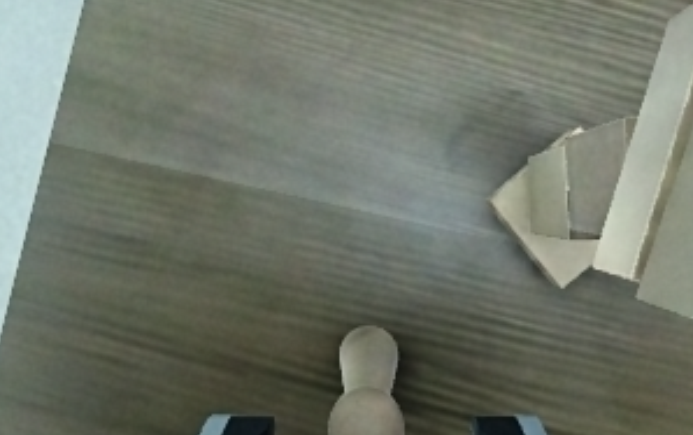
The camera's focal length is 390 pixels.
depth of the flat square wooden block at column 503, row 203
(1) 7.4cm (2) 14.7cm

(2)

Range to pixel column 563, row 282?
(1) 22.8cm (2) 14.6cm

(2)

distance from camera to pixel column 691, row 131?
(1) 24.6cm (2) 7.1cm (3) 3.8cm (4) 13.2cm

(2)

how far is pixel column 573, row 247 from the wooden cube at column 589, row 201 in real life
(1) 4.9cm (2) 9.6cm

(1)

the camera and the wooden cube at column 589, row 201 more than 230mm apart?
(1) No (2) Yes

(1)

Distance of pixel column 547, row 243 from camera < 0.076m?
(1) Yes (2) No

(2)

